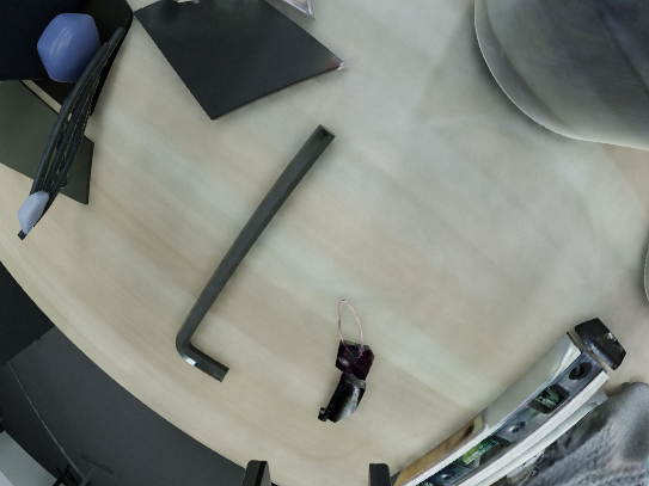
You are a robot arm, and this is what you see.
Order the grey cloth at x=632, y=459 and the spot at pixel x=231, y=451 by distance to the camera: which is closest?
The grey cloth at x=632, y=459.

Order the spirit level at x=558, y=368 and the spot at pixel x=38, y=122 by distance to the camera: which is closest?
The spirit level at x=558, y=368.

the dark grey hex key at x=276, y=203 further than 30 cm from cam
No.

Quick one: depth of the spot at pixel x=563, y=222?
Approximately 13.4 cm.

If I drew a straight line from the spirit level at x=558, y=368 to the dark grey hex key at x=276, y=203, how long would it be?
Approximately 16.8 cm.

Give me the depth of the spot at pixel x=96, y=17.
Approximately 13.4 cm.

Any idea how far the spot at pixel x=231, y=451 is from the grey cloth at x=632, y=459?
Approximately 29.9 cm.

